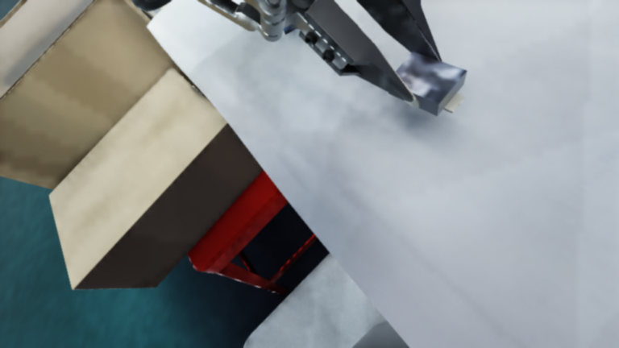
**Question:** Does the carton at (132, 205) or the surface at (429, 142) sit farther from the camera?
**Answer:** The carton at (132, 205) is the more distant one.

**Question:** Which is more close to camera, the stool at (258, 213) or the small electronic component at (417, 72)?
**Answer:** The closer one is the small electronic component.

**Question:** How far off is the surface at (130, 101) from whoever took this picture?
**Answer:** Roughly 0.595 metres from the viewpoint.

